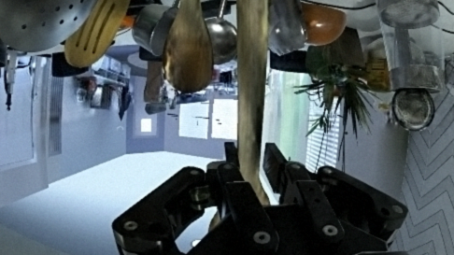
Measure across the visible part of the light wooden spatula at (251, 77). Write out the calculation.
Actual span ≈ 2.1 cm
Endpoints: (237, 77), (266, 77)
Span in the image = 266 − 237 = 29 px
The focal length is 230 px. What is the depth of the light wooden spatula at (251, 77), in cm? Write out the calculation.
Distance = focal length × actual span / span in the image = 230 × 2.1 / 29 = 16.7 cm
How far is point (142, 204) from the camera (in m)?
0.087
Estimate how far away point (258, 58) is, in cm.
15.7
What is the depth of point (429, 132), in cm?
73.3
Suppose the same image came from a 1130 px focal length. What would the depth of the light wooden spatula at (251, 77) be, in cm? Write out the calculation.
Distance = focal length × actual span / span in the image = 1130 × 2.1 / 29 = 81.8 cm
